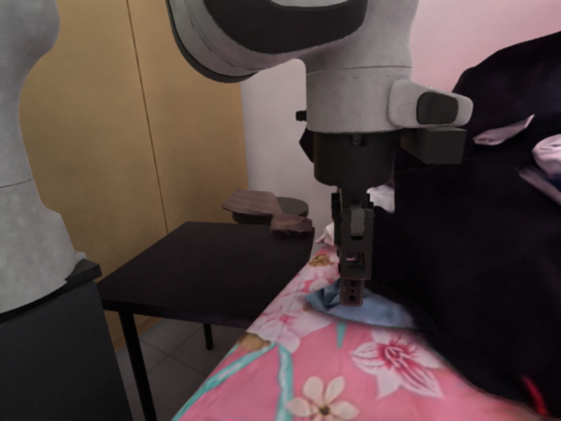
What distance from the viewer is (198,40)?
0.221 m

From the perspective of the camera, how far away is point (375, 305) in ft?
1.012

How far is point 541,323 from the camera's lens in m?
0.251

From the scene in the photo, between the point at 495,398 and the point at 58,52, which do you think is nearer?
the point at 495,398

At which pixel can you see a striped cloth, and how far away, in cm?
(293,224), 79.0 cm

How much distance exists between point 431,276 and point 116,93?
39.43 inches

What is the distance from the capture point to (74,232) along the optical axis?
33.72 inches

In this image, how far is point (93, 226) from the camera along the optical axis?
0.900 meters

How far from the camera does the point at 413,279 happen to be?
0.343m

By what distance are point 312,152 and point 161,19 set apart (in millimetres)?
796

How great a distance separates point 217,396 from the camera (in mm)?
234

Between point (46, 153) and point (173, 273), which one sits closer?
point (173, 273)

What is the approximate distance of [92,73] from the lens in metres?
0.846

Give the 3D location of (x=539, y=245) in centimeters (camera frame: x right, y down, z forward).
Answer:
(26.3, 3.5, 29.6)

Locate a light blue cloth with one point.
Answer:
(380, 300)

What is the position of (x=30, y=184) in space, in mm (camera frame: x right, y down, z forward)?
(-315, -33, 367)

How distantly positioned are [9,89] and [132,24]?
0.777 metres

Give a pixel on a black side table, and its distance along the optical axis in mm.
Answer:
[195, 266], 662 mm

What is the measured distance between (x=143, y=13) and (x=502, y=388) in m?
1.241
